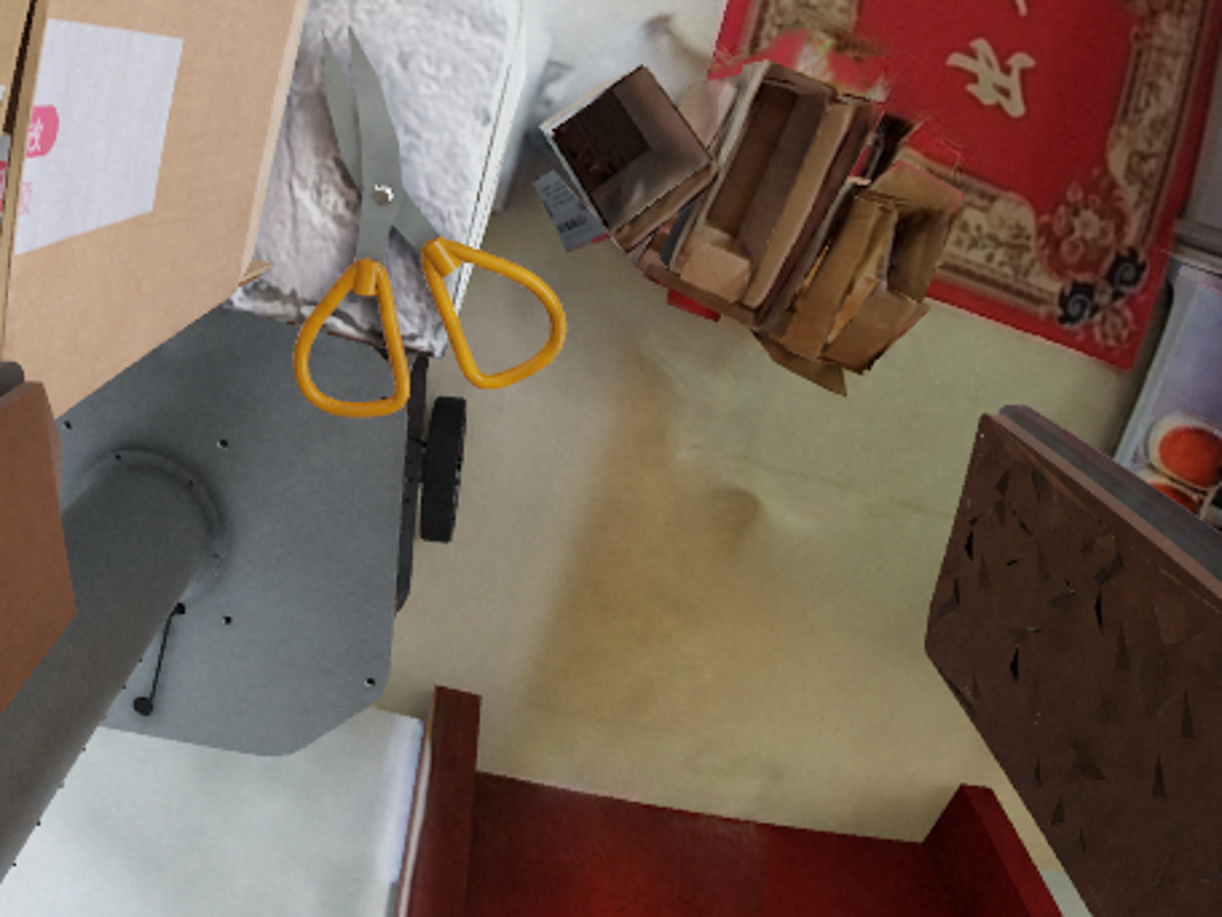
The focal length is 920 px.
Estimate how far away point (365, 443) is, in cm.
94.7
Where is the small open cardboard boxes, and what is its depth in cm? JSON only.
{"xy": [880, 221], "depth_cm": 83.7}
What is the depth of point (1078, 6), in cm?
105.8
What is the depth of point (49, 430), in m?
0.080
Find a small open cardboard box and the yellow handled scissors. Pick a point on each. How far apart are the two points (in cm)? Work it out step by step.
Small open cardboard box: at (631, 132), depth ~ 117.5 cm
Yellow handled scissors: at (360, 116), depth ~ 38.3 cm
Difference in the image plane ~ 37.0 cm
Depth difference = 117.5 - 38.3 = 79.2 cm
Total distance = sqrt(difference in the image plane**2 + depth difference**2) = sqrt(37.0**2 + 79.2**2) = 87.4 cm
